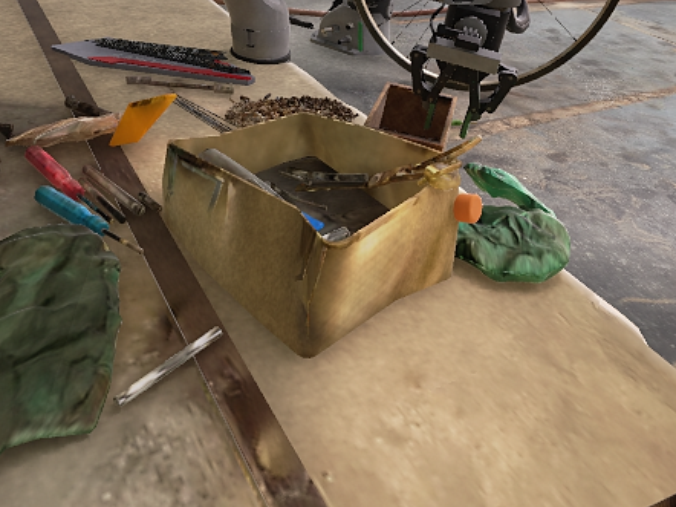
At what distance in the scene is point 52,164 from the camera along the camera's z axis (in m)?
0.767

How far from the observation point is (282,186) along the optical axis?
778 millimetres

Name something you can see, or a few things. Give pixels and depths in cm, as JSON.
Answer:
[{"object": "dark green cloth", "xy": [16, 388], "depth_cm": 49.6}, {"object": "bright green cloth", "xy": [520, 242], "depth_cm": 72.4}, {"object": "yellowish tool box", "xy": [300, 308], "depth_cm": 57.7}]

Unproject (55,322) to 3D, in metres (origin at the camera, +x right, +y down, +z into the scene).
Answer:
(-0.250, 0.061, 0.556)

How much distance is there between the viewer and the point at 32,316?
553 mm

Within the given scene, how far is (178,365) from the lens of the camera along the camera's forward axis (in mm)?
549

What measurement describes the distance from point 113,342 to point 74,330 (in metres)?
0.035

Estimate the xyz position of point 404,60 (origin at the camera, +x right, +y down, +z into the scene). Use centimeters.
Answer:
(16.0, -46.2, 150.8)

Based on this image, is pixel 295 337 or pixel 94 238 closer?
pixel 295 337

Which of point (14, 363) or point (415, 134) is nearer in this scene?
point (14, 363)

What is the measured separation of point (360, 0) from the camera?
4.749ft

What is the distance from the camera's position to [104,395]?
0.522 metres

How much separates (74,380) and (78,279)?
126 millimetres

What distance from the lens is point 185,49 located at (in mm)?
1156

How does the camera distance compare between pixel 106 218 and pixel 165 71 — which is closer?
pixel 106 218

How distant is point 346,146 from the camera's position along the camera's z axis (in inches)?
31.04

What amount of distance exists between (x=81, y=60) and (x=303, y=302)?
2.504ft

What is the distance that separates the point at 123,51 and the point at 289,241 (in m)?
0.724
